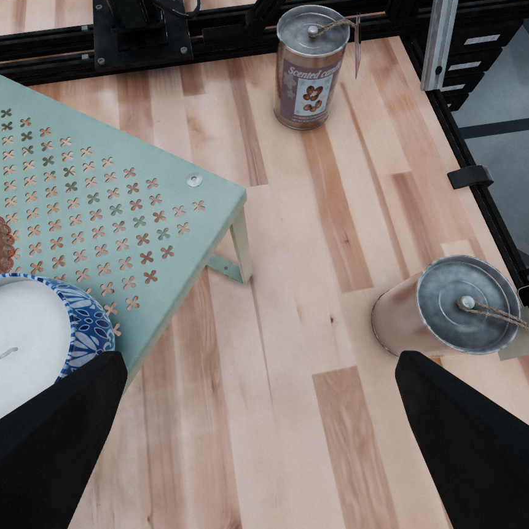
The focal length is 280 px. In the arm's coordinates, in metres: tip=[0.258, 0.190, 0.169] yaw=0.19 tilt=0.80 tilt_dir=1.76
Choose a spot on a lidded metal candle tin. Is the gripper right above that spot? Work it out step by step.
Lidded metal candle tin: pixel (303, 106)
Going straight down, the gripper lands at: (261, 370)
Error right in the picture ≈ 0.049 m
Error up in the picture ≈ 0.299 m
Picture right, in the arm's axes = (cos(yaw), sin(yaw)) = (cos(0.19), sin(0.19)) = (0.982, 0.189)
Picture up, in the arm's axes = (-sin(yaw), cos(yaw)) = (-0.189, 0.982)
Move = error right × picture right + error up × picture up = 0.049 × (0.982, 0.189) + 0.299 × (-0.189, 0.982) = (-0.008, 0.303) m
Target = tip + move = (0.258, 0.190) + (-0.008, 0.303) = (0.250, 0.493) m
Length of the move = √((-0.008)² + 0.303²) = 0.303 m
Lined up (within 0.02 m)? 0.303 ≥ 0.02, so no
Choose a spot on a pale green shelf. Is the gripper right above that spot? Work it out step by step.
Pale green shelf: pixel (149, 164)
Going straight down, the gripper lands at: (261, 370)
Error right in the picture ≈ -0.067 m
Error up in the picture ≈ 0.118 m
Picture right, in the arm's axes = (cos(yaw), sin(yaw)) = (cos(0.19), sin(0.19)) = (0.982, 0.189)
Picture up, in the arm's axes = (-sin(yaw), cos(yaw)) = (-0.189, 0.982)
Move = error right × picture right + error up × picture up = -0.067 × (0.982, 0.189) + 0.118 × (-0.189, 0.982) = (-0.088, 0.103) m
Target = tip + move = (0.258, 0.190) + (-0.088, 0.103) = (0.170, 0.293) m
Length of the move = √((-0.088)² + 0.103²) = 0.135 m
Lined up (within 0.02 m)? 0.135 ≥ 0.02, so no
